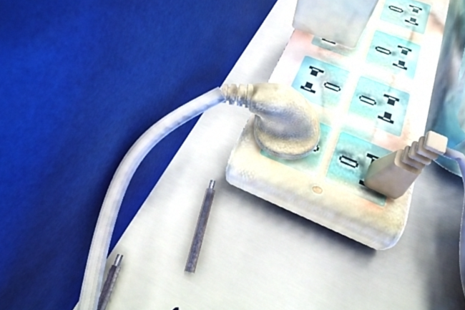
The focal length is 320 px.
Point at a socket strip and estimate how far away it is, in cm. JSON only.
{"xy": [355, 81], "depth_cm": 19.3}
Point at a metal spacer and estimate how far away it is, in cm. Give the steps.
Location: (199, 230)
Endpoints: (189, 271), (213, 180)
Apparent size = sqrt((213 - 189)**2 + (271 - 180)**2) = 94 px
Actual size ~ 4.9 cm
Distance from the camera = focal length * actual size / apparent size = 320 * 4.9 / 94 = 16.7 cm
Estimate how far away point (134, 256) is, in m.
0.171
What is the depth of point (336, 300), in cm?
16.6
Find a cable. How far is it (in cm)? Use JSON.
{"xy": [463, 248], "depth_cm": 14.8}
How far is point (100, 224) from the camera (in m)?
0.133
